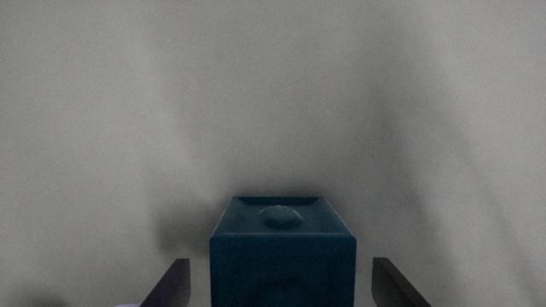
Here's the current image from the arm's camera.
**Question:** How far is the point at (75,44) from my fingertips?
Options: 6 inches | 3 inches
**Answer:** 6 inches

**Question:** offset fingertips→the point at (479,201), gripper frame, all three axes
Options: right: 5 inches, down: 1 inch, forward: 1 inch | left: 5 inches, up: 1 inch, forward: 1 inch | left: 5 inches, down: 1 inch, forward: 1 inch | right: 5 inches, up: 1 inch, forward: 1 inch
**Answer:** right: 5 inches, up: 1 inch, forward: 1 inch

**Question:** What distance is the point at (281,134) from the camera at?
Options: 57 inches | 26 inches | 5 inches | 12 inches
**Answer:** 5 inches

